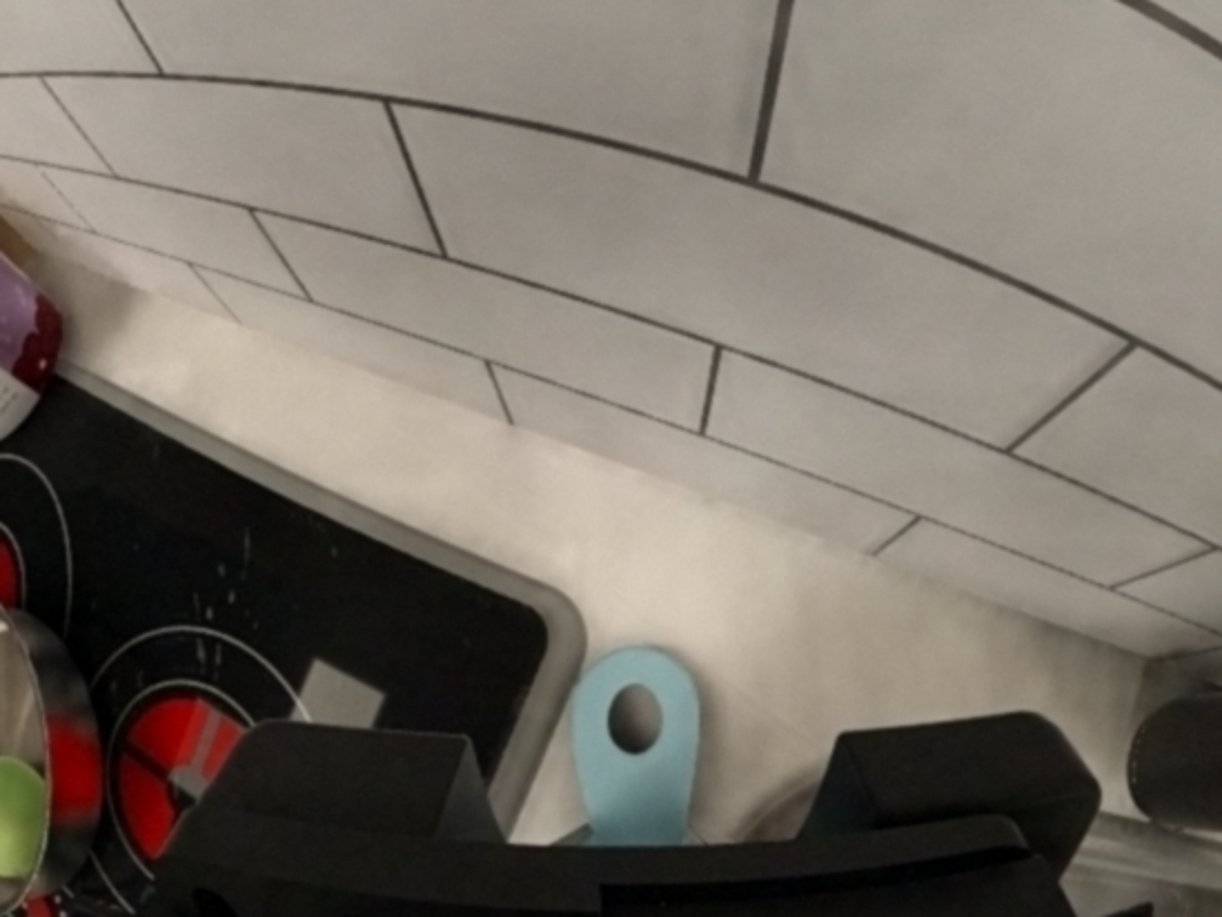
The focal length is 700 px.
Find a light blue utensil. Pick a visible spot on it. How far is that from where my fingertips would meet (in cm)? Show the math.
Where the fingertips would meet: at (635, 838), depth ≈ 14.5 cm
Light blue utensil: at (637, 817), depth ≈ 13.6 cm
Forward = object depth - fingertip depth = 13.6 - 14.5 = -0.9 cm
Right of the fingertips ≈ 0.0 cm
Down from the fingertips ≈ -1.1 cm
Distance = √(forward² + right² + down²) = √((-0.9)² + 0.0² + (-1.1)²) = 1.4 cm
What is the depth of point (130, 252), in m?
0.172
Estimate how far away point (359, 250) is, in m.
0.123
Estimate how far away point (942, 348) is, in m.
0.086
